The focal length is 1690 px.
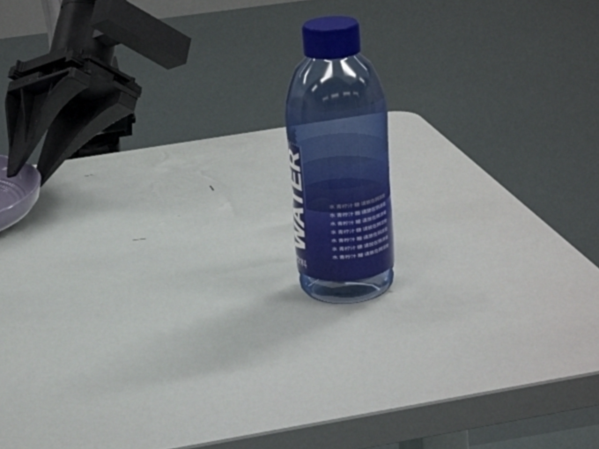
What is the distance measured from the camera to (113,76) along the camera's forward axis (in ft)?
4.861

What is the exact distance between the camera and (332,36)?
1.185m

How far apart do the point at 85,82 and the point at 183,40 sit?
0.094m

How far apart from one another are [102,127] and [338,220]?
1.196ft

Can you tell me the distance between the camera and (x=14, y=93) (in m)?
1.517

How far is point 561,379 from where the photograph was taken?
111.3cm

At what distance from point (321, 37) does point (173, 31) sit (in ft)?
1.038

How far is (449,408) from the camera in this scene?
43.25 inches

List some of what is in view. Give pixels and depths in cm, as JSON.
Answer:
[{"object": "blue drink bottle", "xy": [346, 239], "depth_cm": 122.2}]

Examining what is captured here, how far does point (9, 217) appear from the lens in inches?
55.91

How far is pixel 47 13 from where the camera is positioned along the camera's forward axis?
5.682 feet

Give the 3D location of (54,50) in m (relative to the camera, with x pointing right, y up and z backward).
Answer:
(-0.219, 0.155, -1.503)

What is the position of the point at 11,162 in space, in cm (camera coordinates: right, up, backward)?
(-25.8, 5.6, -150.7)

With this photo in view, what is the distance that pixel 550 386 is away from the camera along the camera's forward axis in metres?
1.112

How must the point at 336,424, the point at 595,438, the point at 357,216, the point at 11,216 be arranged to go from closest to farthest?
the point at 336,424
the point at 357,216
the point at 11,216
the point at 595,438

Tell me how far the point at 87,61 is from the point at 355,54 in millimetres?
354

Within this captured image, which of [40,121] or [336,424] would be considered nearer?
[336,424]

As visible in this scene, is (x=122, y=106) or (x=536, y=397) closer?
(x=536, y=397)
